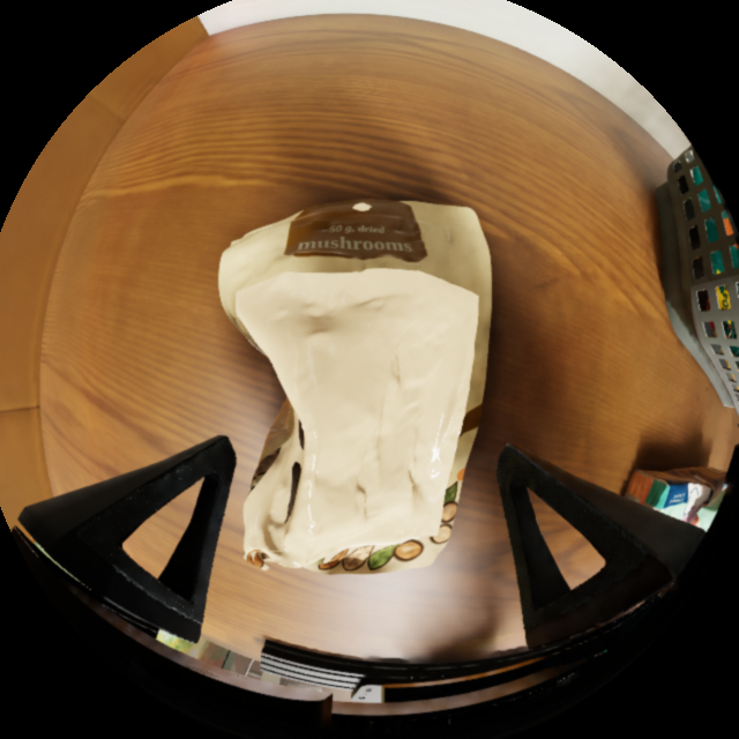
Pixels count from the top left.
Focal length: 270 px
**Question:** please estimate depth for the grey plastic basket at (x=671, y=311)
Measure in mm. Digits only.
**Answer:** 136

**Question:** depth of the spot at (x=234, y=437)
Measure in mm. Digits only.
**Answer:** 149

**Question:** Depth of the spot at (x=514, y=299) from the viewer (mm)? Digits only.
**Answer:** 144

**Question:** The spot at (x=622, y=323) — depth (mm)? Digits only.
**Answer:** 143

**Question:** If I'm looking through this camera, how far away is the spot at (x=601, y=441) (mm)? Digits only.
**Answer:** 147

